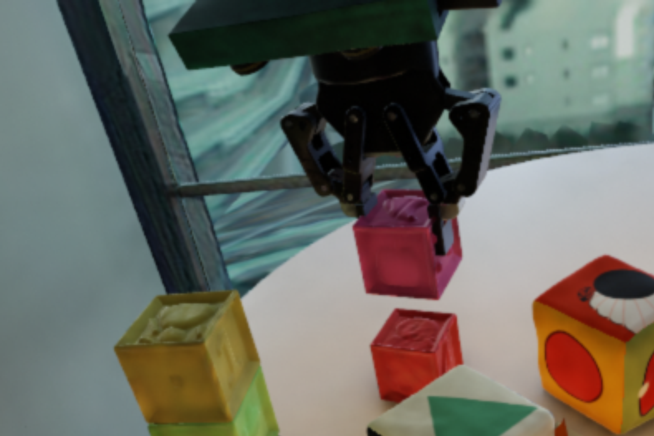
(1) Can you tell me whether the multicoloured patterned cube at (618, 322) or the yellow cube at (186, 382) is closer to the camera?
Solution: The yellow cube.
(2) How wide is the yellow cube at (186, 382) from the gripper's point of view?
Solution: 8.1 cm.
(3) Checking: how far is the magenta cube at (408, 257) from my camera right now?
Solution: 42.2 cm.
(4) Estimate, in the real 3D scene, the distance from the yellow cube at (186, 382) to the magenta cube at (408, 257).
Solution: 15.9 cm.
